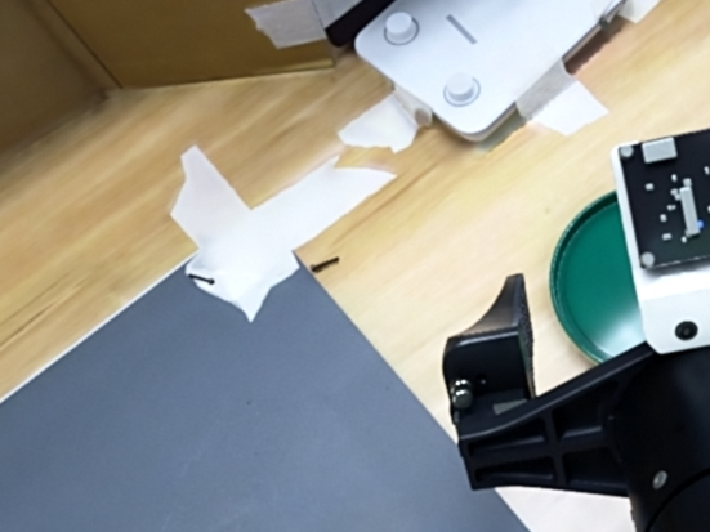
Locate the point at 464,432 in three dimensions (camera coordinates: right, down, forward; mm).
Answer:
(31, 47, 293)

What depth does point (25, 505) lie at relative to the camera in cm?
45.1

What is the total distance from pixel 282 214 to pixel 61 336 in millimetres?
114

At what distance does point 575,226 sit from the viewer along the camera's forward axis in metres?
0.434

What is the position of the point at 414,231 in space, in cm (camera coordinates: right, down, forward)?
(2.6, -1.5, 46.1)

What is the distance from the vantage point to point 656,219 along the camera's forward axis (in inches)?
10.24

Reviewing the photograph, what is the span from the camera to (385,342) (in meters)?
0.440

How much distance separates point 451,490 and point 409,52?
0.204 meters

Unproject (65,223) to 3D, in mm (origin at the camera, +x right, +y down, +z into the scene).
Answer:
(-137, -20, 515)

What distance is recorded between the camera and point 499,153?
467 millimetres

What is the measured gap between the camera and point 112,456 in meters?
0.450

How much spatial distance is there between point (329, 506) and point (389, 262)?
0.109 meters

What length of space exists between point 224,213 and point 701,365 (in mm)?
280

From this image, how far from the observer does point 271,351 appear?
0.452 metres

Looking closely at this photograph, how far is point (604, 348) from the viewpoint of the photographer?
40.9 centimetres

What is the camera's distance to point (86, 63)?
1.706 ft
